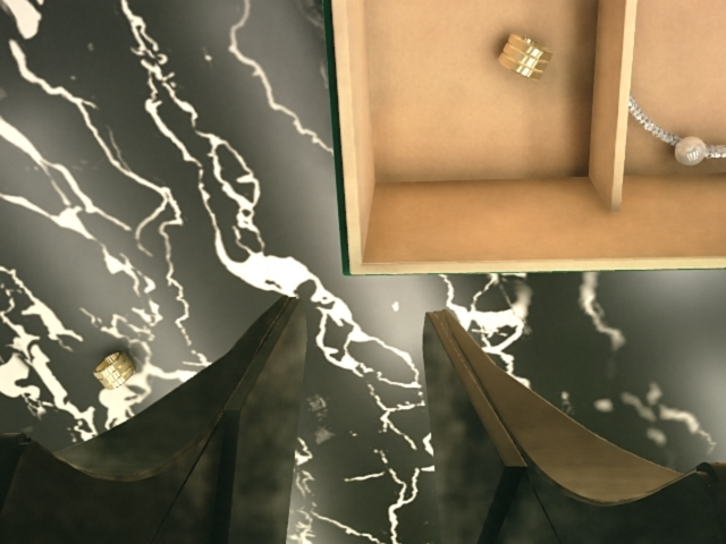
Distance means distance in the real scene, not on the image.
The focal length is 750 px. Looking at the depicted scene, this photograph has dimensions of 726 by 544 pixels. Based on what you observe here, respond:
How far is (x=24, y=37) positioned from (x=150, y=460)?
7.86 inches

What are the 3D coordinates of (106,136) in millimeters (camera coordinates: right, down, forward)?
(-83, -44, 242)

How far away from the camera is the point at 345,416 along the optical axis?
286 mm

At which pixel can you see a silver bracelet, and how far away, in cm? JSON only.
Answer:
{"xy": [693, 153], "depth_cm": 21.6}

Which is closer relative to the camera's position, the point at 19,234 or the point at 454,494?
the point at 454,494

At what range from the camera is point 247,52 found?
22.7cm

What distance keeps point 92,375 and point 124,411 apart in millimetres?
19

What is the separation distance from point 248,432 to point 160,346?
0.188m

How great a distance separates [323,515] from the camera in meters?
0.309

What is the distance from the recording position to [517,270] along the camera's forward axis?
0.184 metres

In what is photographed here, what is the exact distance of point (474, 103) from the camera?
0.225 meters

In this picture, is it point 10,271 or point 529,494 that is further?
point 10,271

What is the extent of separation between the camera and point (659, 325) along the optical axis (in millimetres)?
259

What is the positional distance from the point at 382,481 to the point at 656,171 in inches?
6.13

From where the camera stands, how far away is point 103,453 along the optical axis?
0.247ft

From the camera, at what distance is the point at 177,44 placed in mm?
228

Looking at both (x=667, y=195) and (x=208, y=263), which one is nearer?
(x=667, y=195)

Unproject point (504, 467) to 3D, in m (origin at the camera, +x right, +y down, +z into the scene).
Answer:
(0.015, 0.020, 0.078)
